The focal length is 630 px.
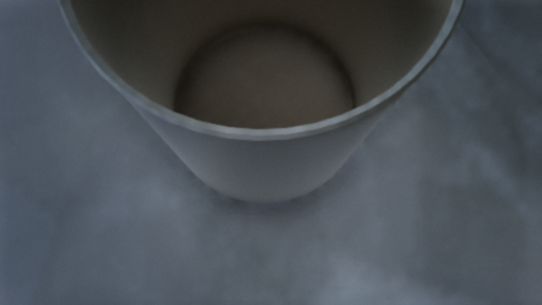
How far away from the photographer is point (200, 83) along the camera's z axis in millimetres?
208

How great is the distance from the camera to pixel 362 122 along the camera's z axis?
0.113 metres

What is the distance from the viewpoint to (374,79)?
18.0 centimetres

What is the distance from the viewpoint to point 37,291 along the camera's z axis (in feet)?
0.615

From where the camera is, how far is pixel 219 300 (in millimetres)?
193

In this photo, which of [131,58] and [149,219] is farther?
[149,219]

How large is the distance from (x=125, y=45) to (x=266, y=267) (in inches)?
3.31

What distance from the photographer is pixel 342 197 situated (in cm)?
20.5

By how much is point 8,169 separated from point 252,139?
12.5 cm

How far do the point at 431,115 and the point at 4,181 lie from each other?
0.454ft

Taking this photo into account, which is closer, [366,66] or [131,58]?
[131,58]

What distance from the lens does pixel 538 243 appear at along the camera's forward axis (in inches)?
7.57

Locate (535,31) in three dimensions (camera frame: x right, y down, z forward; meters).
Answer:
(0.079, -0.036, 0.189)

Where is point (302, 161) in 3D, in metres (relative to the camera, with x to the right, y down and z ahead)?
(0.006, 0.002, 0.131)

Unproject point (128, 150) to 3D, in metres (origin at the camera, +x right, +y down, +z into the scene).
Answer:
(-0.047, -0.001, 0.207)

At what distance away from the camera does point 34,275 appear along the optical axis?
18.9cm

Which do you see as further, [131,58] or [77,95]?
[77,95]

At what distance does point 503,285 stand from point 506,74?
0.215 ft

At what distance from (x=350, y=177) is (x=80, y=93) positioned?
3.69 inches

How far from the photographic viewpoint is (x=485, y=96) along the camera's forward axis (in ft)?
0.671

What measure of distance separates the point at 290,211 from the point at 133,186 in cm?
5.1

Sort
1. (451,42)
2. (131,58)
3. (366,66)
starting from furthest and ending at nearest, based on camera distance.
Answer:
(451,42) → (366,66) → (131,58)

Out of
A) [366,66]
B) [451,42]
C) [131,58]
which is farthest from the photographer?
[451,42]
